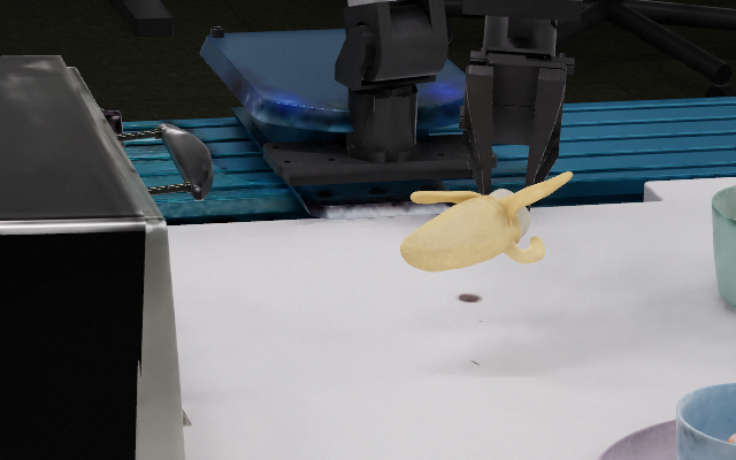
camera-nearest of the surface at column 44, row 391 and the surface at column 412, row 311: surface at column 44, row 391
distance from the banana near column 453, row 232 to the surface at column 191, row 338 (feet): 0.7
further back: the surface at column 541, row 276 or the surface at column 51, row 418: surface at column 541, row 276
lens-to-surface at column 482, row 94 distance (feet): 7.0
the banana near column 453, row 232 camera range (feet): 6.9
